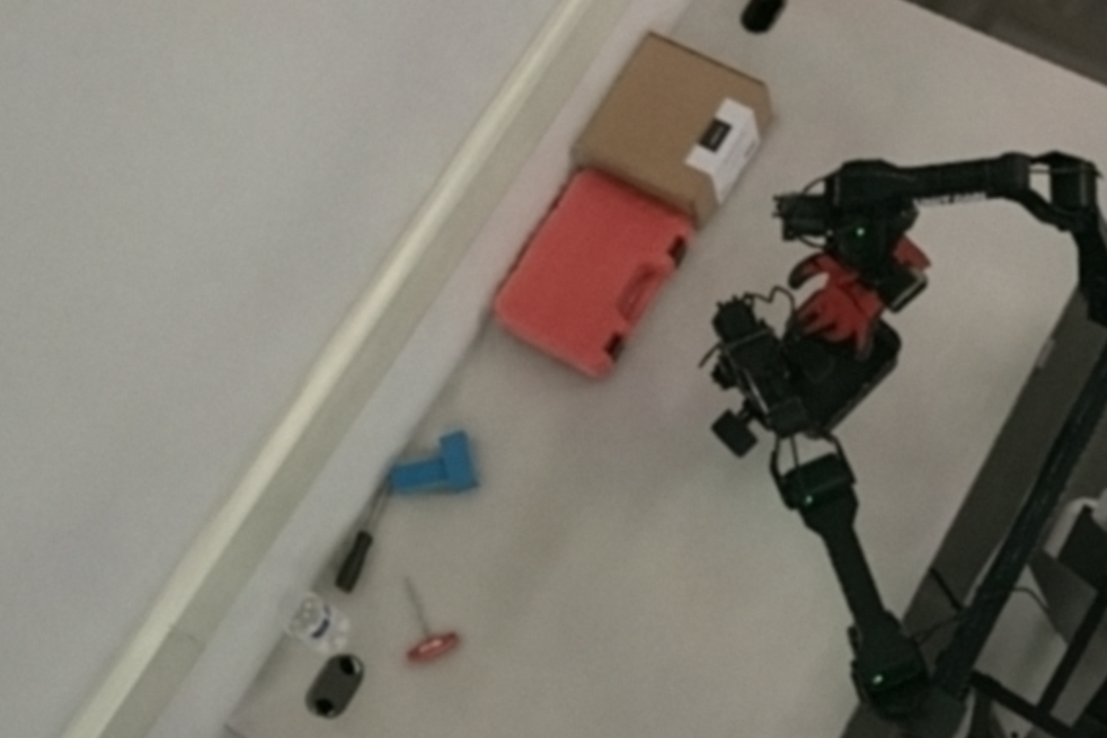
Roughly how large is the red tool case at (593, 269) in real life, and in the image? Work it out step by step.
Real size ~ 29.3 cm
Opposite edges: (542, 349), (644, 193)
Size in pixels = sqrt((644 - 542)**2 + (349 - 193)**2) = 186 px
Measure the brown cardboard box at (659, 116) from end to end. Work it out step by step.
Real size ~ 24.8 cm
Opposite edges: (609, 88), (744, 165)
Size in pixels = sqrt((744 - 609)**2 + (165 - 88)**2) = 155 px
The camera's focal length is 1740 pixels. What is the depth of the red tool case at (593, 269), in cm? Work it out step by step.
Distance = focal length * real size / size in pixels = 1740 * 29.3 / 186 = 274.1 cm
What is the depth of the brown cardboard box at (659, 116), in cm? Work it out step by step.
Distance = focal length * real size / size in pixels = 1740 * 24.8 / 155 = 278.4 cm
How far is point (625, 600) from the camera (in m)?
2.523
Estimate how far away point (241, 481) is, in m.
2.236
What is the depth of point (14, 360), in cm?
172.9
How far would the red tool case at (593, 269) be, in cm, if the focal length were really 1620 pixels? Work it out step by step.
Distance = focal length * real size / size in pixels = 1620 * 29.3 / 186 = 255.2 cm
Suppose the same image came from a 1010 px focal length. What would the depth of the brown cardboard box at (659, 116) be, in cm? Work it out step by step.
Distance = focal length * real size / size in pixels = 1010 * 24.8 / 155 = 161.6 cm
